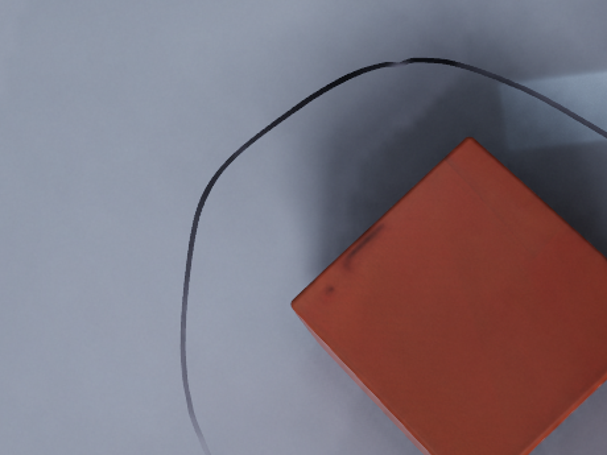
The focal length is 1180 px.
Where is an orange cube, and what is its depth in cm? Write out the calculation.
Location: (552, 323)
Endpoints: (384, 214), (572, 412)
Size in the image = √((572 - 384)² + (412 - 214)²) = 273 px
Real size ≈ 5.0 cm
Distance from the camera = focal length × real size / size in the image = 1180 × 5.0 / 273 = 21.6 cm
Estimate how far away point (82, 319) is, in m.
0.290
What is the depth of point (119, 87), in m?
0.306
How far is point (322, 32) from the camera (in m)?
0.298
